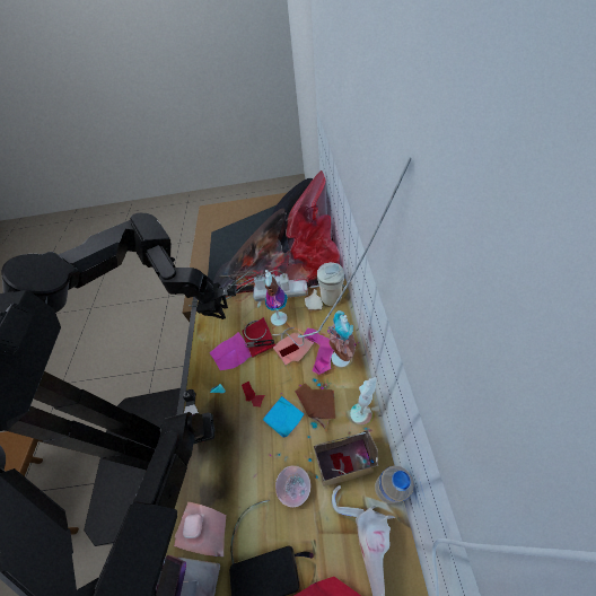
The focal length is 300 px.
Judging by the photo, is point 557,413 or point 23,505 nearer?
point 557,413

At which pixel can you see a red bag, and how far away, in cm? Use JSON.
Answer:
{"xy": [307, 245], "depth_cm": 122.7}

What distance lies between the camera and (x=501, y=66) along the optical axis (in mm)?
226

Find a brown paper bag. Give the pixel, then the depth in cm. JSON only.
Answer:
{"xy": [359, 454], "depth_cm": 80.0}

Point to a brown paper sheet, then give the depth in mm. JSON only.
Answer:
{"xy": [320, 410], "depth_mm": 891}

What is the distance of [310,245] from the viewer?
4.043 ft

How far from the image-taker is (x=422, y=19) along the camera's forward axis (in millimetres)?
331

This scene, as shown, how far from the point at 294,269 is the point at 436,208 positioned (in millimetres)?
911

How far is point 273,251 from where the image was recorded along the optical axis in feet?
4.346

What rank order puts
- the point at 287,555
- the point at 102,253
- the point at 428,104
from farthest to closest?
the point at 102,253
the point at 287,555
the point at 428,104

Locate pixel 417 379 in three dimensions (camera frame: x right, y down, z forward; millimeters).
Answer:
(209, 145, 512)

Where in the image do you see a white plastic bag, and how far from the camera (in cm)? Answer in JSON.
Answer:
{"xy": [373, 534], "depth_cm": 62.4}

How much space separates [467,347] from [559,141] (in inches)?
8.30

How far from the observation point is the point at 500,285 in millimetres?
259

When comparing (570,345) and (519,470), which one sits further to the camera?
(519,470)

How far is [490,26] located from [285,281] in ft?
3.009

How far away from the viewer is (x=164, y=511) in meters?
0.524

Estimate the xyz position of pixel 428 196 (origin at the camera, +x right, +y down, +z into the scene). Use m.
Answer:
(0.165, -0.126, 0.375)

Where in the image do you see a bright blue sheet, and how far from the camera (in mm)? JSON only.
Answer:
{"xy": [287, 422], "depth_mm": 882}

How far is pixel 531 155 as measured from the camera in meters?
0.209

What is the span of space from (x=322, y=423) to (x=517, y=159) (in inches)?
31.86

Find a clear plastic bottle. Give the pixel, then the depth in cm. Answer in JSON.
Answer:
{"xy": [380, 487], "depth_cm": 64.0}

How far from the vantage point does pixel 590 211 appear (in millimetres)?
172
